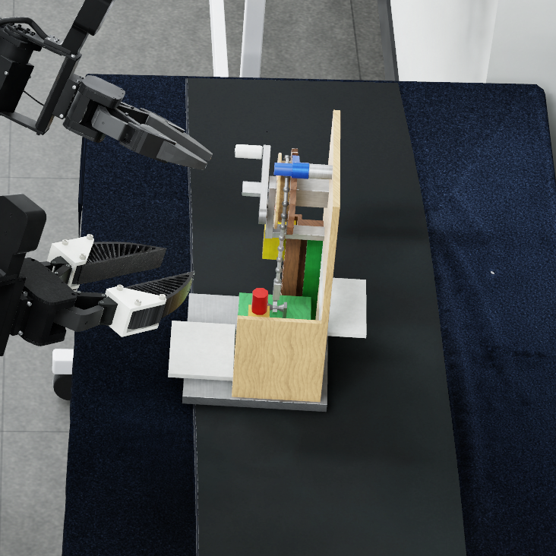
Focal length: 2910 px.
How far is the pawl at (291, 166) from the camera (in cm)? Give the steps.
Physical size: about 3.8 cm
Opposite edges: (274, 165), (309, 168)
Size in the image = sqrt((309 - 274)^2 + (168 - 165)^2) = 35 px
Depth = focal length * physical size / size in the image = 2910 * 3.8 / 35 = 315.9 cm
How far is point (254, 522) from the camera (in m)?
3.210
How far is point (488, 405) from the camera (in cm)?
339.1
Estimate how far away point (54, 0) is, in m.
5.152
